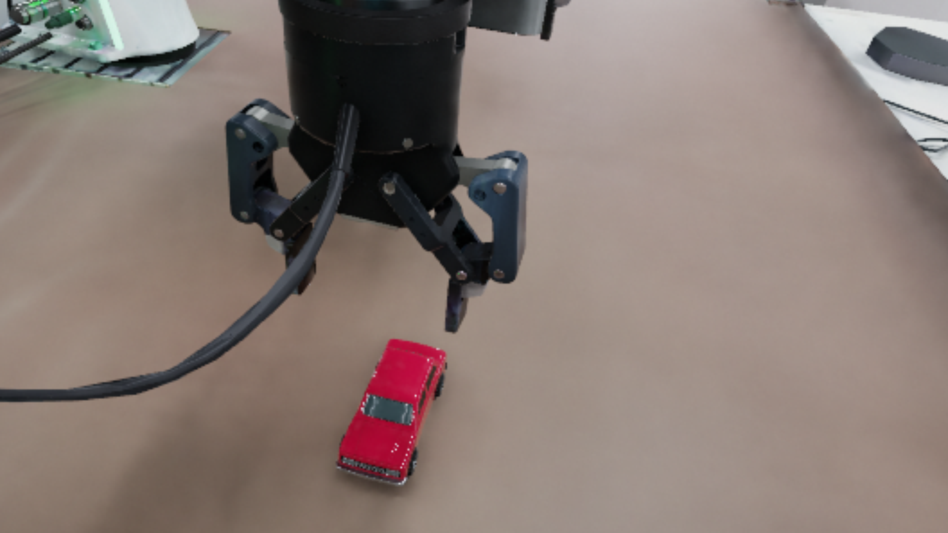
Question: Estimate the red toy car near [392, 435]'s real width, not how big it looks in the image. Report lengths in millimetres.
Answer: 42

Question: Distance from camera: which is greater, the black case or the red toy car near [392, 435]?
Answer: black case

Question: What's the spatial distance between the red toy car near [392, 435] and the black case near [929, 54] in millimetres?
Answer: 1163

